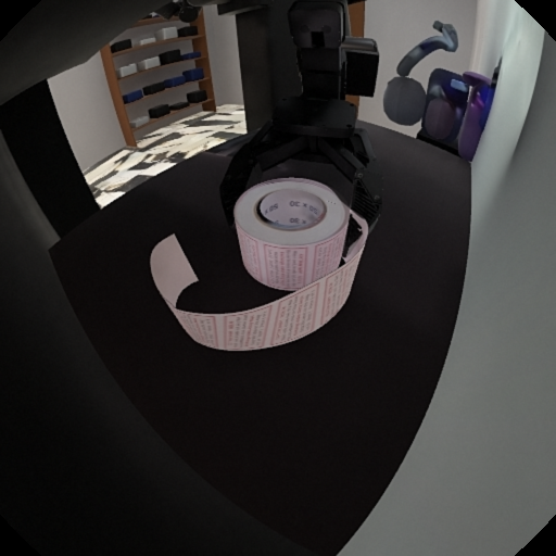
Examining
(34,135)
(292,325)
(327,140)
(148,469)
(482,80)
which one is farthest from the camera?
(34,135)

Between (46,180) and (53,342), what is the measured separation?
821 millimetres

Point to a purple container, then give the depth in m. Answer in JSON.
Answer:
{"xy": [479, 83], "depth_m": 0.283}

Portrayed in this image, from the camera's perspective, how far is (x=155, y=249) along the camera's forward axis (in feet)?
0.520

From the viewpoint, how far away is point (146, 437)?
120 millimetres

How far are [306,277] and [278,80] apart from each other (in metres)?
0.762

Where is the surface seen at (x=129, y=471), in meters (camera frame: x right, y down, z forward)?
(-0.062, 0.081, 0.070)

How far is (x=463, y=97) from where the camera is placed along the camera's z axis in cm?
37.6

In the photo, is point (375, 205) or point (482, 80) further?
point (482, 80)

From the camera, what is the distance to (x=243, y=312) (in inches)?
4.97

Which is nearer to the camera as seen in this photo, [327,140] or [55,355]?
[55,355]

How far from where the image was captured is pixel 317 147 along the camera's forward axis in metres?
0.236

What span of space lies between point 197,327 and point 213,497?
0.107m

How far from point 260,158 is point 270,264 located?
4.40 inches

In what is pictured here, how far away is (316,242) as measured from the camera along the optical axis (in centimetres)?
16.0

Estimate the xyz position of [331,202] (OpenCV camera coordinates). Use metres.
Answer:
(0.042, -0.059, 0.187)

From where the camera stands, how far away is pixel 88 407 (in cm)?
8.8

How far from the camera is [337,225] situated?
17.0cm
